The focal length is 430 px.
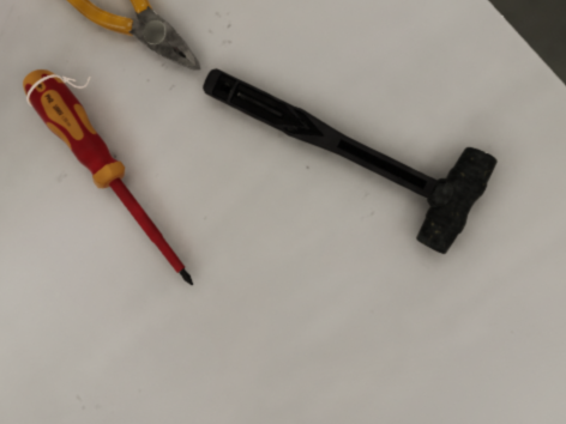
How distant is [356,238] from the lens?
31.2 centimetres

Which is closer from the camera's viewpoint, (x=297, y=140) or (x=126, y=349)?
(x=297, y=140)

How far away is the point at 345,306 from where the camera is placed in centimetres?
31.5

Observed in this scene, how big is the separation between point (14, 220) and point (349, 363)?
0.295 metres

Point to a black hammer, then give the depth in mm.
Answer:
(451, 201), 275 mm

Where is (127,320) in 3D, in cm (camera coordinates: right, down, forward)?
(-12.4, 8.6, 34.4)

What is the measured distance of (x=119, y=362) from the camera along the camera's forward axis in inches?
13.61

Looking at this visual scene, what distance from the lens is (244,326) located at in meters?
0.328

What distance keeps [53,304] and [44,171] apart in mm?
110

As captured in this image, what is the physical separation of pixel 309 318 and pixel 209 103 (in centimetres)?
18.0

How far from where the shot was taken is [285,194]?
0.320 m

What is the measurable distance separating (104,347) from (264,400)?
0.443 ft

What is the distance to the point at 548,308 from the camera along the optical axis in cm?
29.2

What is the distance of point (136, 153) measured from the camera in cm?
33.9

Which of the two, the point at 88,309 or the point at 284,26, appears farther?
the point at 88,309

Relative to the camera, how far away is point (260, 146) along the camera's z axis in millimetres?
322

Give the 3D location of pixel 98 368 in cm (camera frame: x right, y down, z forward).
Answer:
(-14.9, 12.6, 34.9)

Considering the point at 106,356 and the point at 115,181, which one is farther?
the point at 106,356
